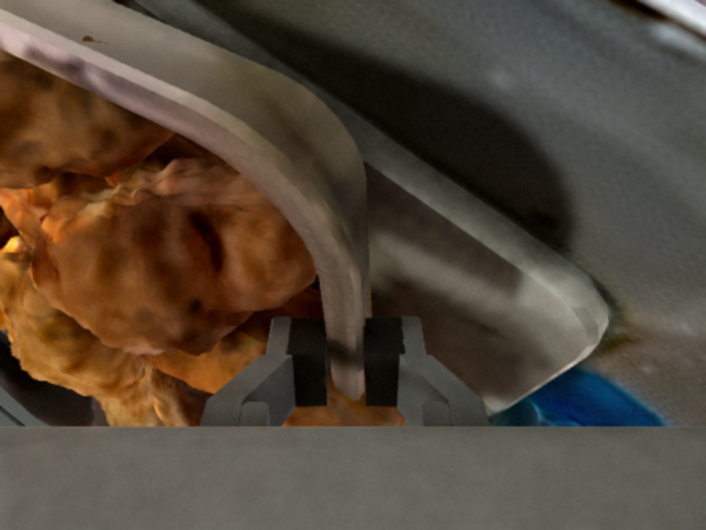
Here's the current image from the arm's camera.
> Tell me which of the fried chicken @ (192, 253) and the spot at pixel (359, 406) is more distant from the lens. Answer in a sentence.
For the fried chicken @ (192, 253) versus the spot at pixel (359, 406), the deeper object is the spot at pixel (359, 406).
> the depth at the spot at pixel (610, 84)? Answer in a sentence.
From the lens, the spot at pixel (610, 84) is about 12.9 cm away.
> State how much farther from the camera the spot at pixel (197, 173) is than the spot at pixel (673, 36). Answer in a sentence.
The depth gap between the spot at pixel (673, 36) and the farther spot at pixel (197, 173) is 4.4 cm.
> What's the z-distance of the spot at pixel (481, 43) from the camera? Answer in a sentence.
The spot at pixel (481, 43) is at a depth of 14.0 cm.
> I want to know how far the spot at pixel (105, 326) is from the camera. Answer in a sentence.
The camera's distance to the spot at pixel (105, 326) comes out to 17.1 cm.
